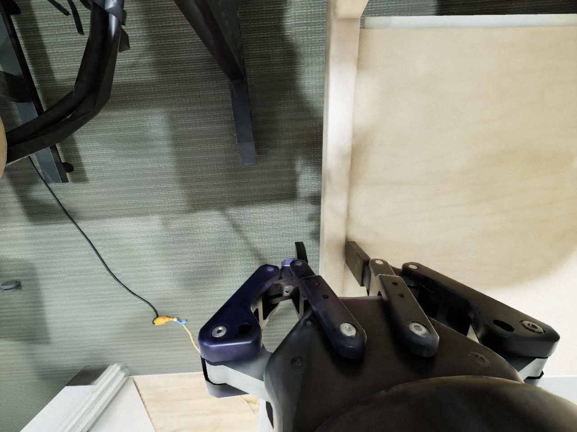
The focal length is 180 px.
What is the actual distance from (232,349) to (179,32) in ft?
3.379

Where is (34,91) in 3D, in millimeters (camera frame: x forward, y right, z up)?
(676, -944, 464)

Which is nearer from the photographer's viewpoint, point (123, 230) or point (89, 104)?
point (89, 104)

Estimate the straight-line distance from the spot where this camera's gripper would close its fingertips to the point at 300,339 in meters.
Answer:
0.103

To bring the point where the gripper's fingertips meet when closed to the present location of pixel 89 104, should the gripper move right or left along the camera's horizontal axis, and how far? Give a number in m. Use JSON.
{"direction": "left", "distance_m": 0.111}

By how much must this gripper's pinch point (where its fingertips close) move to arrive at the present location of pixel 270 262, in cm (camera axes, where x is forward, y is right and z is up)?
(76.7, -12.4, -20.5)

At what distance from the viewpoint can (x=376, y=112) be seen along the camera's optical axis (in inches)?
5.36

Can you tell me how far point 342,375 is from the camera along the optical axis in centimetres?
5.7

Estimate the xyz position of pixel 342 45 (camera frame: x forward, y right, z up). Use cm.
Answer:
(12.2, 3.6, 11.4)

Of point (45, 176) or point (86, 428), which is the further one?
point (86, 428)

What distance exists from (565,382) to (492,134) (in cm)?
144.7

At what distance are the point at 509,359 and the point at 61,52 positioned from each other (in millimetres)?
1315

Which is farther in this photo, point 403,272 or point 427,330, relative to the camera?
point 403,272

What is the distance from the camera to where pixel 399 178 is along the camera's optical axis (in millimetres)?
150

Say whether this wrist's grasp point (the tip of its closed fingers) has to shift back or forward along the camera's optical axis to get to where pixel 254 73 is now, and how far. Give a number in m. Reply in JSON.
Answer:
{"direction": "forward", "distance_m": 0.548}

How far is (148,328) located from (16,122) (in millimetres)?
1119

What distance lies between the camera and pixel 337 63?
0.409 feet

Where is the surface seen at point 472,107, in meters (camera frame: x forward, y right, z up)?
(0.136, 0.138, 0.081)

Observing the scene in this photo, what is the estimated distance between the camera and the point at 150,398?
1.192m

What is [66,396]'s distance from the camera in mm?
960

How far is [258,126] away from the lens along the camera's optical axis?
2.510ft

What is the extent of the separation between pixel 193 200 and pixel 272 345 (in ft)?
3.081

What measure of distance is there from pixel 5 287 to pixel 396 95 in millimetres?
1734

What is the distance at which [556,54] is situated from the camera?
128mm

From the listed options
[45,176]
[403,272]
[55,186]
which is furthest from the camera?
[55,186]

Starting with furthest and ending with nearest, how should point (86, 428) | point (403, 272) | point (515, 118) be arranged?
point (86, 428), point (515, 118), point (403, 272)

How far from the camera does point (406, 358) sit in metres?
0.062
